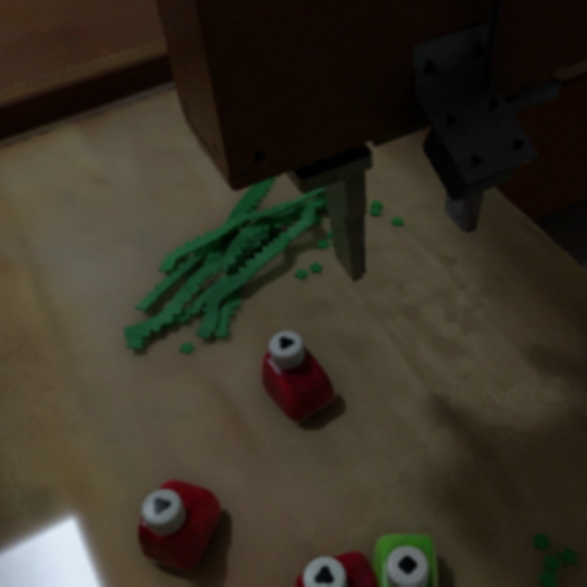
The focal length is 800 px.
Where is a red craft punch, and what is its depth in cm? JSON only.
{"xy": [294, 396], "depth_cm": 35.5}
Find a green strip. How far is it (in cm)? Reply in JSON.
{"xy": [166, 286], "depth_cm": 42.1}
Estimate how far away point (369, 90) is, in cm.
24.7
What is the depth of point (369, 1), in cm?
22.5
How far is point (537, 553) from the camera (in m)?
0.319
